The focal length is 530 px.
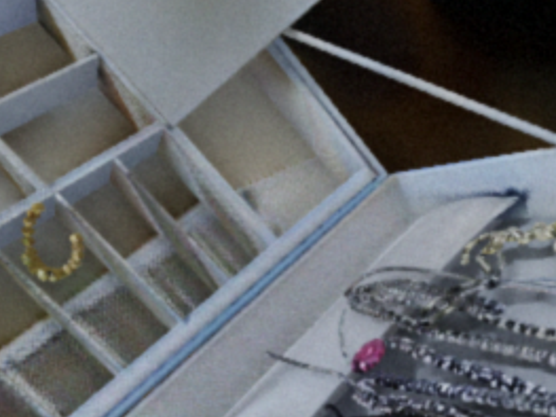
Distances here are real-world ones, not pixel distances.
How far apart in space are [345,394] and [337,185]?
0.409ft

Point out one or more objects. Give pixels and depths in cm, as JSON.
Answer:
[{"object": "gold beaded necklace", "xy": [546, 231], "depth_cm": 16.4}, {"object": "gold hoop earring", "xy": [28, 261], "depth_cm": 20.5}]

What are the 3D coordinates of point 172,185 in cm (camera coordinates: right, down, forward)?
(-3.9, -0.7, 24.1)

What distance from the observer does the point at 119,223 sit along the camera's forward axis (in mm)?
229

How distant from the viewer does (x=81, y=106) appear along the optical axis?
24.1 cm

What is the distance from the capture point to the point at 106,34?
0.23 m

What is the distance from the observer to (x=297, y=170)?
0.863 feet

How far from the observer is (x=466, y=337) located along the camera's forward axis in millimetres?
141

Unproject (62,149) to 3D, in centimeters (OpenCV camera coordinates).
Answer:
(-7.6, -1.9, 23.2)

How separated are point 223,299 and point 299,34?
114 millimetres

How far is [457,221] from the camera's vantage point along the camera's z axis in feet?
0.66

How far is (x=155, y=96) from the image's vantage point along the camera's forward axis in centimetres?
22.6

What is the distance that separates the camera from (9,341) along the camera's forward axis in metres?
0.20
